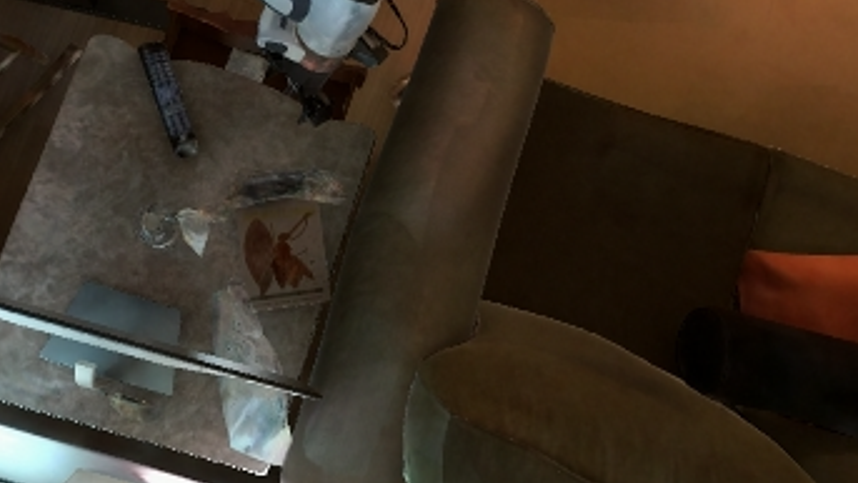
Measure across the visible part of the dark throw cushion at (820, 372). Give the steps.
True size: about 16.4 cm
Edges: (808, 422), (830, 335)
Size in pixels = sqrt((830 - 808)^2 + (422 - 335)^2) = 90 px
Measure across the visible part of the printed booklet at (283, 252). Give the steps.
True size: about 15.2 cm
Edges: (240, 258), (325, 247)
Size in pixels = sqrt((325 - 240)^2 + (258 - 247)^2) = 86 px
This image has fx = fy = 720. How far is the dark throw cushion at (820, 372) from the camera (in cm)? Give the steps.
Distance = focal length * true size / size in pixels = 720 * 16.4 / 90 = 131.2 cm
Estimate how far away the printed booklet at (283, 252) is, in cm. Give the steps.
Distance = focal length * true size / size in pixels = 720 * 15.2 / 86 = 127.3 cm
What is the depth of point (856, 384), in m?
1.280
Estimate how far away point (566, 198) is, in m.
1.476
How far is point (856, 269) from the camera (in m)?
1.508
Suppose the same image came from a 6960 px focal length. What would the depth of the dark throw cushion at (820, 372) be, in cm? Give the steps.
Distance = focal length * true size / size in pixels = 6960 * 16.4 / 90 = 1268.3 cm
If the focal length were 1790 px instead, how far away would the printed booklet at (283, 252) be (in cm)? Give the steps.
Distance = focal length * true size / size in pixels = 1790 * 15.2 / 86 = 316.4 cm
